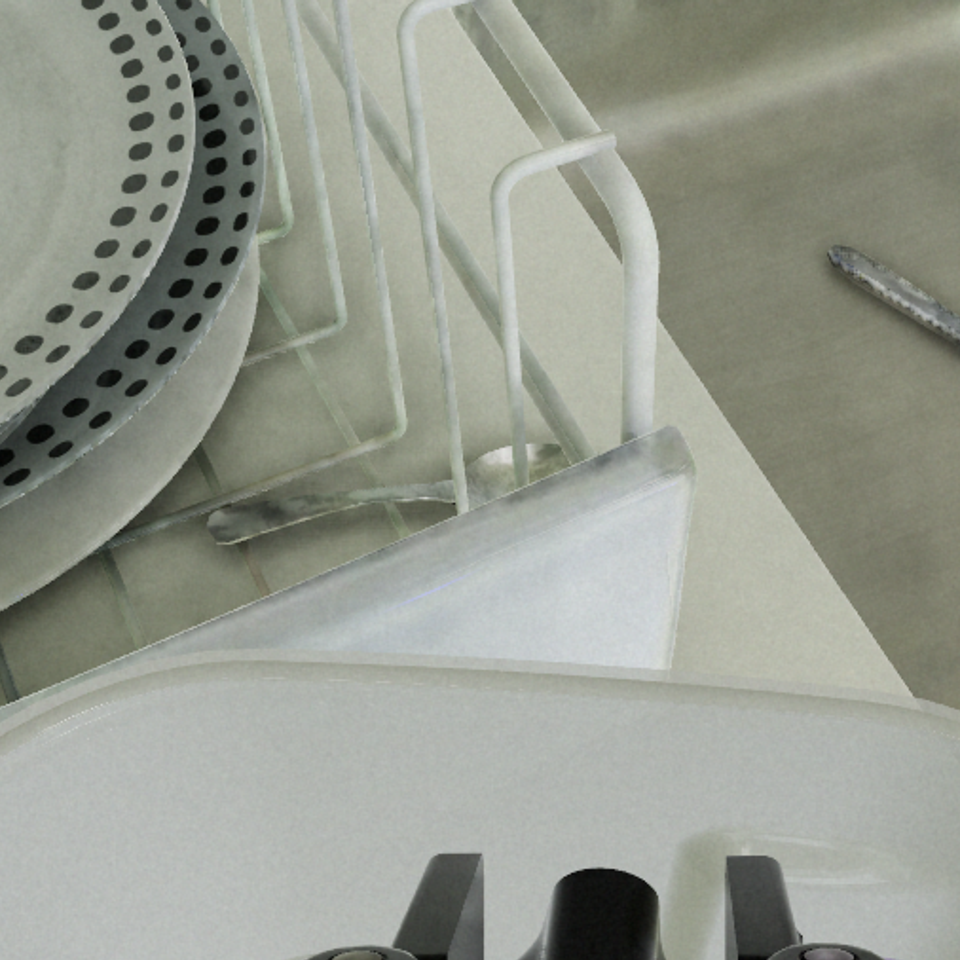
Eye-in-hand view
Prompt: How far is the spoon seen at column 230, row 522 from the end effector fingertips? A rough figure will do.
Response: 27 centimetres

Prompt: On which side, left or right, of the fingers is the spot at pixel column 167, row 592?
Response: left

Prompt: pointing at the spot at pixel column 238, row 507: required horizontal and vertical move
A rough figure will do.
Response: 11 centimetres left / 4 centimetres up

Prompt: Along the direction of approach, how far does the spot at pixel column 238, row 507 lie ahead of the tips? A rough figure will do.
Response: 25 centimetres

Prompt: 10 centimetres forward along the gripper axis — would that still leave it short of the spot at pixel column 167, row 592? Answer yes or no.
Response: yes

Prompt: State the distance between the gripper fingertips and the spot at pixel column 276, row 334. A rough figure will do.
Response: 33 centimetres

